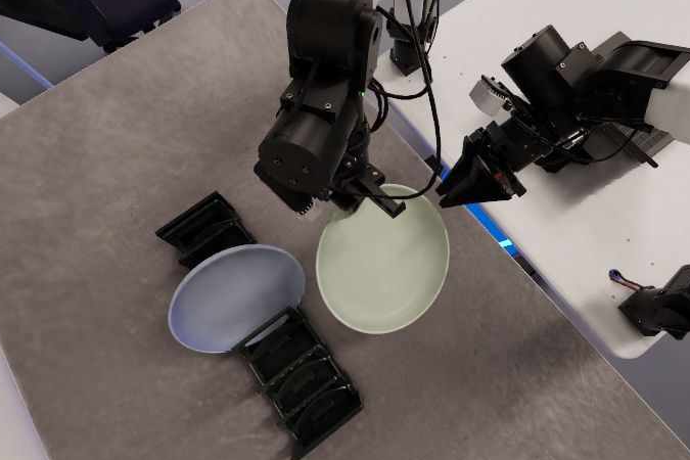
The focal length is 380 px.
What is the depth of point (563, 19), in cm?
77.6
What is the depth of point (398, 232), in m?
0.525
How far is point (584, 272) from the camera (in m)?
0.629
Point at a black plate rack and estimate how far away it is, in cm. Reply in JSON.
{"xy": [293, 379], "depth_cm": 58.0}
